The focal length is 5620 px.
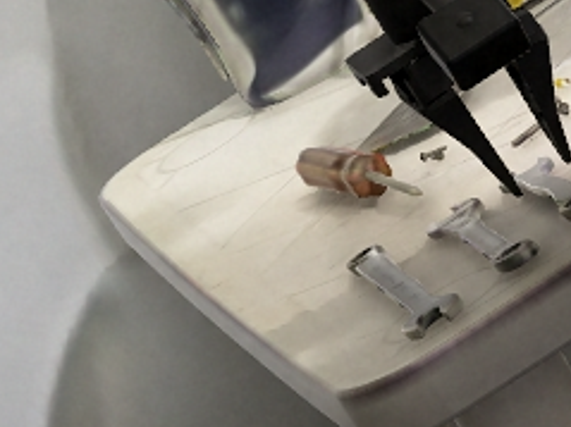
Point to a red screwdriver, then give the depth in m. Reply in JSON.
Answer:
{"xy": [354, 168], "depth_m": 3.071}

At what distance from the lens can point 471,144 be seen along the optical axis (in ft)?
9.24

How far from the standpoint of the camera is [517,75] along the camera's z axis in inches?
112.40

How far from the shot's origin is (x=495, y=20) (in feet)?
8.94

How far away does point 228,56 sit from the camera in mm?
3436

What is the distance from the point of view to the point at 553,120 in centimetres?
282.8

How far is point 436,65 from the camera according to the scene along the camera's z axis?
110.14 inches
